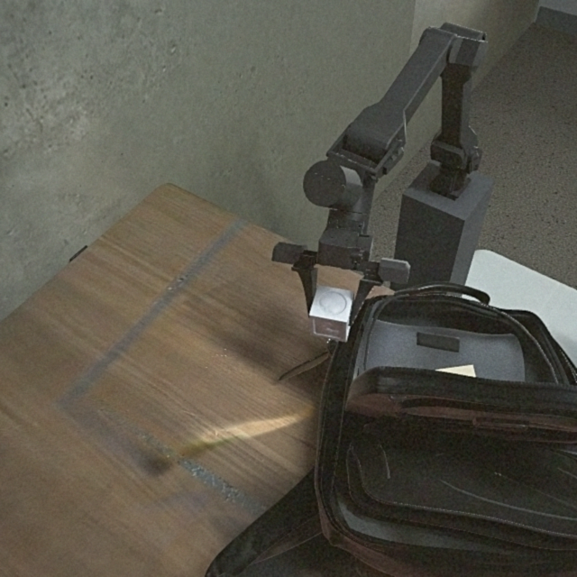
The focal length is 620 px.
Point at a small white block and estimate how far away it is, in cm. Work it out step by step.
Location: (329, 319)
Edge pixels: (326, 337), (335, 288)
Apparent span = sqrt((335 - 326)**2 + (337 - 288)**2) = 50 px
Real span ~ 7.2 cm
Depth = focal length * real span / apparent span = 620 * 7.2 / 50 = 89.3 cm
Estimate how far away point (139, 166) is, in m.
1.254
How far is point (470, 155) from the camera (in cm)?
115.2
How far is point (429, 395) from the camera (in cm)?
61.2
